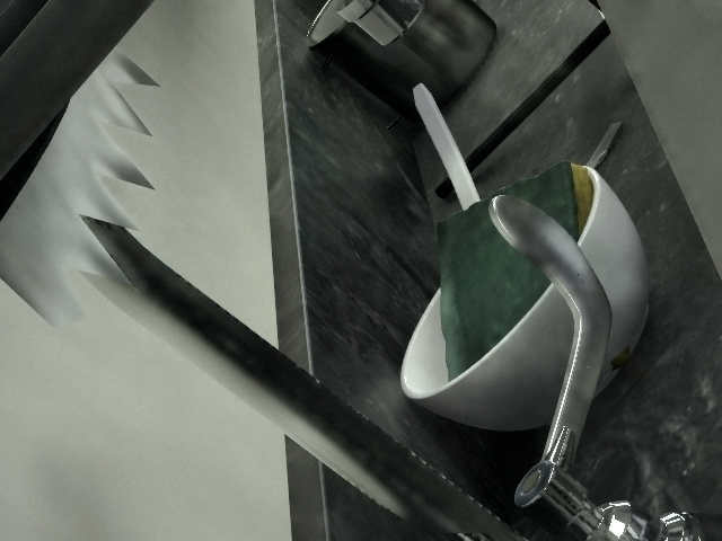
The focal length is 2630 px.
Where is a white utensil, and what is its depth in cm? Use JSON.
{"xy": [438, 131], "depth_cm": 111.8}
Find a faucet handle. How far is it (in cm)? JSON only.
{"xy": [560, 254], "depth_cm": 89.0}
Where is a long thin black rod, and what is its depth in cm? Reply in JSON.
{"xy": [522, 111], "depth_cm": 130.4}
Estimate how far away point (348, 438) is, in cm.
71.2
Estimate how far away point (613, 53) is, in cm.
130.0
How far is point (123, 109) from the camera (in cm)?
50.3
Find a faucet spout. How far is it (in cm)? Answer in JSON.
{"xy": [305, 409], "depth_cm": 70.8}
